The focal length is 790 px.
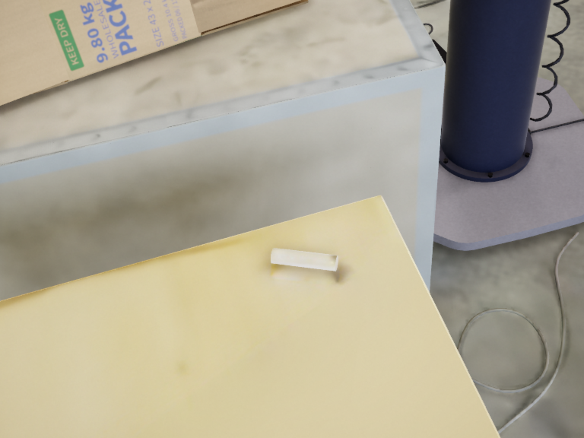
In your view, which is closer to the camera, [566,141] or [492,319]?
[492,319]

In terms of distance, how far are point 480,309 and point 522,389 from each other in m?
0.183

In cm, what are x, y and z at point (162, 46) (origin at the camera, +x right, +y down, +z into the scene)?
(-15.3, -20.4, 93.4)

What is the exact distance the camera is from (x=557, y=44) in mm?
2004

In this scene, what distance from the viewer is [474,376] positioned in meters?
1.436

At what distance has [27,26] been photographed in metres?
0.864

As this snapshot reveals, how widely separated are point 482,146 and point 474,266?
24.6 cm

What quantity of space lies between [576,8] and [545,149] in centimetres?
58.9

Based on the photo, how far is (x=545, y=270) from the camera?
1569 mm

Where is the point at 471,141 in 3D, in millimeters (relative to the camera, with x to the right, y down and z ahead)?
(366, -159, 1614)

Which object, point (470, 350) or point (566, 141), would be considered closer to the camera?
point (470, 350)

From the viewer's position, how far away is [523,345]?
1.467 m

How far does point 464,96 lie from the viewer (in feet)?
5.055

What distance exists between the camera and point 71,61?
35.52 inches

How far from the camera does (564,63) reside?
195.6 cm

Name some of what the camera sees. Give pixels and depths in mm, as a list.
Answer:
- white cylinder (330, 260): 691 mm

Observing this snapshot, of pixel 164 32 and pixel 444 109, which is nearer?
pixel 164 32

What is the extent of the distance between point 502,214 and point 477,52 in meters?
0.350
